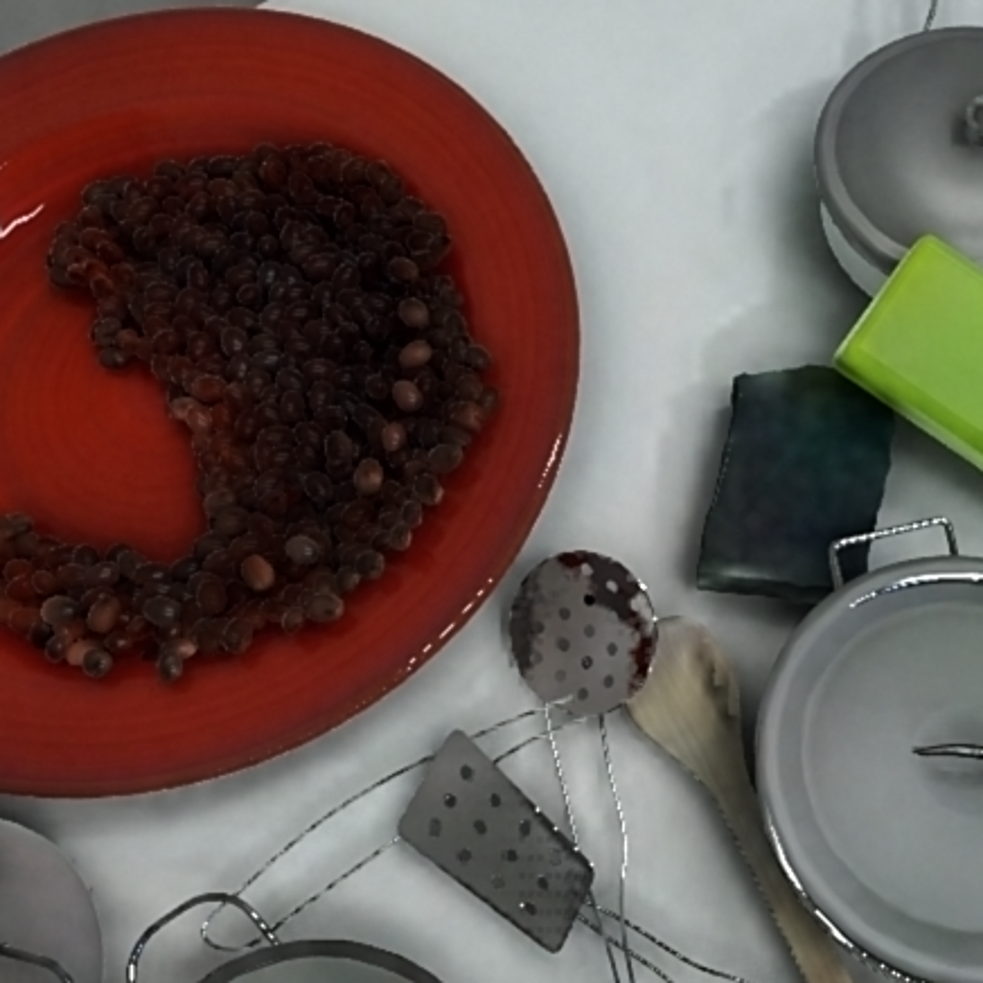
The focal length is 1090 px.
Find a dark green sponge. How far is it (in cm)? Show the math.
Position in the image: (765, 521)
Edges: (776, 597), (823, 365)
Apparent size = sqrt((823 - 776)^2 + (597 - 365)^2) = 237 px
Actual size ≈ 6.9 cm
Depth = focal length * actual size / apparent size = 1090 * 6.9 / 237 = 31.7 cm
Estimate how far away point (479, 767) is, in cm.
28.8
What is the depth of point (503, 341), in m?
0.321
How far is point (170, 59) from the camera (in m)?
0.363
